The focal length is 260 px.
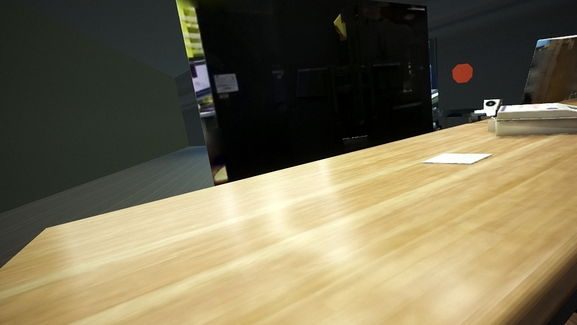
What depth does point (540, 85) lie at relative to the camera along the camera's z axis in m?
1.561

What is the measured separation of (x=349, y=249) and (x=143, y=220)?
38.6 centimetres

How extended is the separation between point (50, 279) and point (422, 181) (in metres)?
0.563

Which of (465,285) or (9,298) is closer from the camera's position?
(465,285)

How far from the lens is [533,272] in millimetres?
207

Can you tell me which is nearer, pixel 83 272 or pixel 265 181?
pixel 83 272

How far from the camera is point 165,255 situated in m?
0.324

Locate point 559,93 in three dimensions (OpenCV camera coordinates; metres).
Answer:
(1.734, -0.438, 1.640)

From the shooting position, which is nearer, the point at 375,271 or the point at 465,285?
the point at 465,285

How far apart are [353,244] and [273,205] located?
19.6 centimetres

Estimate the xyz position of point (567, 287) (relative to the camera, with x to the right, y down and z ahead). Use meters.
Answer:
(0.237, 0.106, 0.218)

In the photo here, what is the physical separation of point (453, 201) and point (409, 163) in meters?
0.257

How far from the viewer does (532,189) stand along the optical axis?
0.363m

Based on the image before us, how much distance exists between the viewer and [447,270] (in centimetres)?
22.2

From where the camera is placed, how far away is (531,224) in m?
0.274

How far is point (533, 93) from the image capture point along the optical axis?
5.245 ft

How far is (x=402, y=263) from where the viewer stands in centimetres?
24.0
